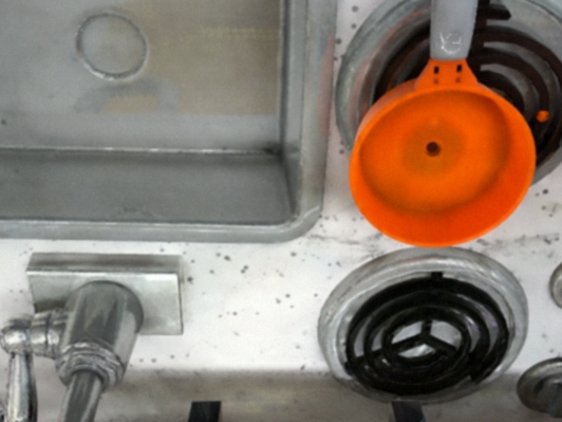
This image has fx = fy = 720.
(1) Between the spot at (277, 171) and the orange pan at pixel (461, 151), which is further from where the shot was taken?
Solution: The spot at (277, 171).
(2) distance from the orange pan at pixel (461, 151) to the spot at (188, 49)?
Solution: 173 mm.
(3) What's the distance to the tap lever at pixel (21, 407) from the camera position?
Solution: 404 mm.
